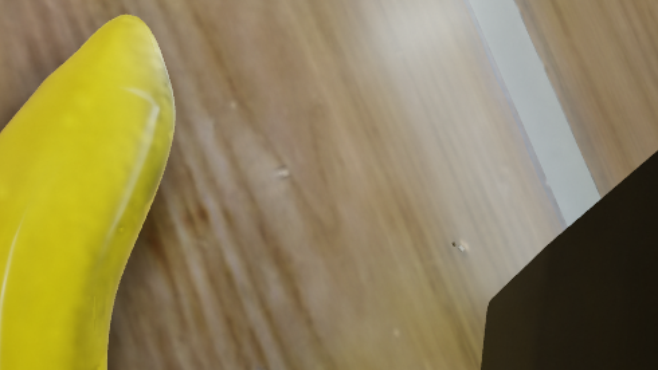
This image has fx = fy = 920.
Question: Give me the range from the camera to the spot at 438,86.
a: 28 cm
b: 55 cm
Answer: a

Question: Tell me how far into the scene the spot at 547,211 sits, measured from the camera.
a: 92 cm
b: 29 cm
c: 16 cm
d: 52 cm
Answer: b

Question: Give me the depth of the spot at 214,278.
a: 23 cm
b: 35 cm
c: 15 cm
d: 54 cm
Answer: a

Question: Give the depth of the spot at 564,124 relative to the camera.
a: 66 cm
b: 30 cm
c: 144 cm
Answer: b

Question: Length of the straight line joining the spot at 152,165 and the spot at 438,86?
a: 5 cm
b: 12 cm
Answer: b

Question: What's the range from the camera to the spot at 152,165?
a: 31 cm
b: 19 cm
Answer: b

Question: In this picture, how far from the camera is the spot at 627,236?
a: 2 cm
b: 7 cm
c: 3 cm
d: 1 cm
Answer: b

